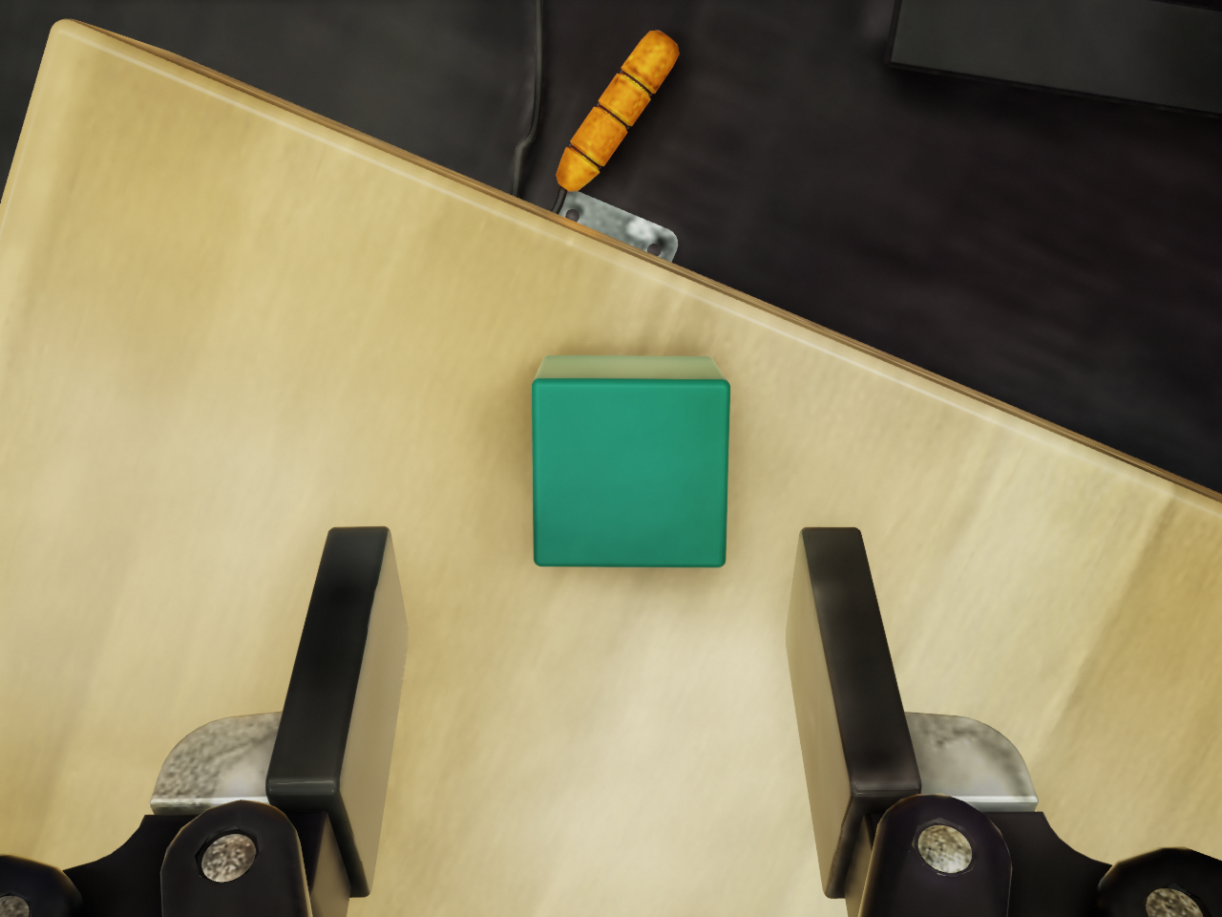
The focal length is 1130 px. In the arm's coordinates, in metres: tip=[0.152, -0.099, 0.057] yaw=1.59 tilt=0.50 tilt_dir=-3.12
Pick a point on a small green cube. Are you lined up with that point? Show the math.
Small green cube: at (597, 457)
Where the gripper would land: (597, 551)
Error right in the image ~ 0.000 m
Error up in the image ~ 0.013 m
Image right, in the arm's axes = (cos(yaw), sin(yaw)) = (cos(1.59), sin(1.59)) = (-0.019, 1.000)
Image up, in the arm's axes = (-sin(yaw), cos(yaw)) = (-1.000, -0.019)
Move = error right * image right + error up * image up = 0.000 * (-0.019, 1.000) + 0.013 * (-1.000, -0.019) = (-0.013, 0.000) m
Goal = tip + move = (0.152, -0.099) + (-0.013, 0.000) = (0.139, -0.099) m
Length of the move = sqrt((-0.013)**2 + 0.000**2) = 0.013 m
Lined up (within 0.02 m)? 0.013 < 0.02, so yes
